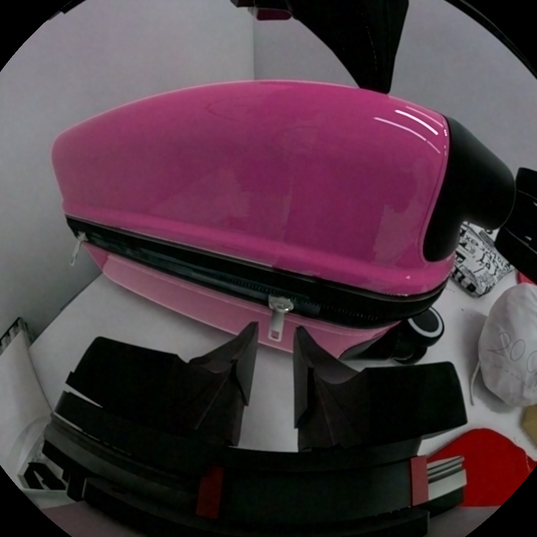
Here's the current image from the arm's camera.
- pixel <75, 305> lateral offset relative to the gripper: 12 inches left
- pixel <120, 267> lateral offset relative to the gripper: 6 inches left
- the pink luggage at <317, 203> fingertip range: 3 inches
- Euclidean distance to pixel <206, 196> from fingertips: 3 inches
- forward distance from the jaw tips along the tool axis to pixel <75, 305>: 2 inches
